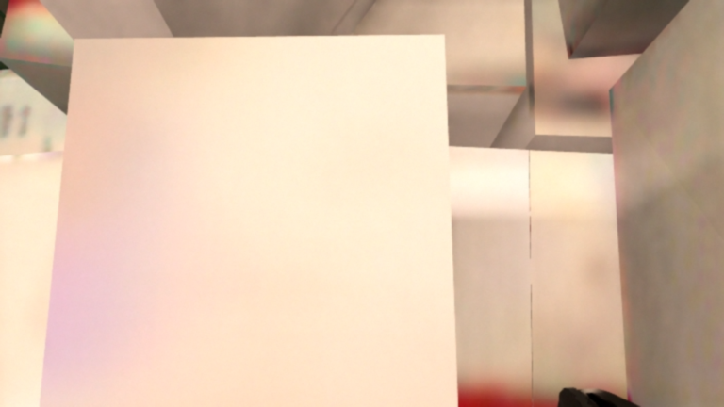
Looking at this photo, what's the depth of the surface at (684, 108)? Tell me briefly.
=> The distance between the lens and the surface at (684, 108) is 184 millimeters.
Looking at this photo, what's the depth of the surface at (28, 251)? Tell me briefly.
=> The distance between the lens and the surface at (28, 251) is 226 millimeters.
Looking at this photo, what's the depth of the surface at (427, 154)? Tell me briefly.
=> The distance between the lens and the surface at (427, 154) is 100 millimeters.
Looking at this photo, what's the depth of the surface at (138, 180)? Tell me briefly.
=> The distance between the lens and the surface at (138, 180) is 99 millimeters.
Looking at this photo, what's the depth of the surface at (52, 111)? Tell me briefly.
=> The distance between the lens and the surface at (52, 111) is 377 millimeters.
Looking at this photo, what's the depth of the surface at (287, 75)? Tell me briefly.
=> The distance between the lens and the surface at (287, 75) is 103 millimeters.
